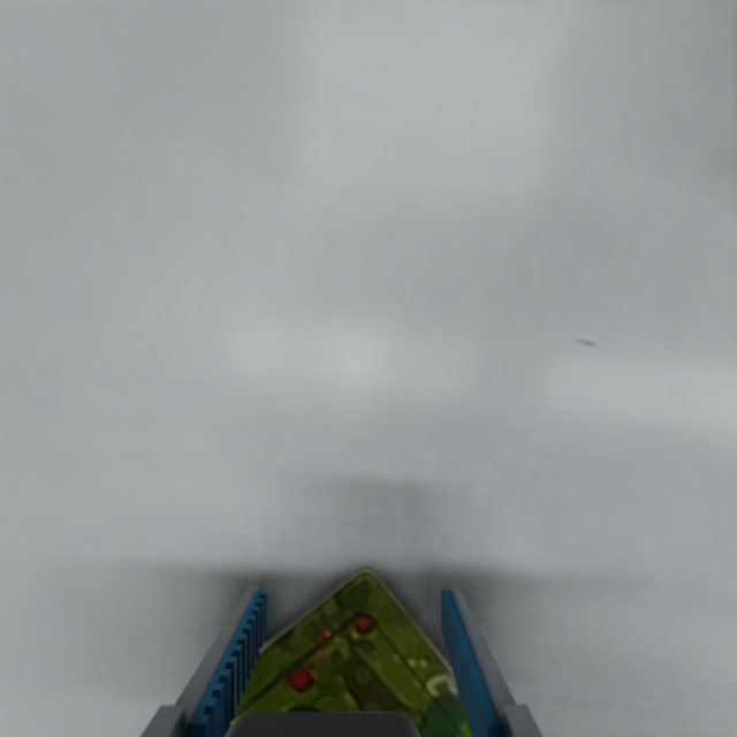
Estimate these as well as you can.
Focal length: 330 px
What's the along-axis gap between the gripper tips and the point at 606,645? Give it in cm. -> About 0.9 cm.
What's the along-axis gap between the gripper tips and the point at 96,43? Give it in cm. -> About 1.0 cm.
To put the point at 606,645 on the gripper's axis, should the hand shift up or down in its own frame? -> Down.
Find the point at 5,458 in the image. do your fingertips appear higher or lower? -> Lower.
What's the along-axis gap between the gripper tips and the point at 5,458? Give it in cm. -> About 1.0 cm.
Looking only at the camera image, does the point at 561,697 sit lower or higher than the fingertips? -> Lower.
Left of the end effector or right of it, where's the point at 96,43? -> Left.
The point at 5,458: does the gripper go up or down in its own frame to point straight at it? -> Up.
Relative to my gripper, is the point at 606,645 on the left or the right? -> Right.
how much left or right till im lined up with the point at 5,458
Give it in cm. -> Left 14.1 cm.
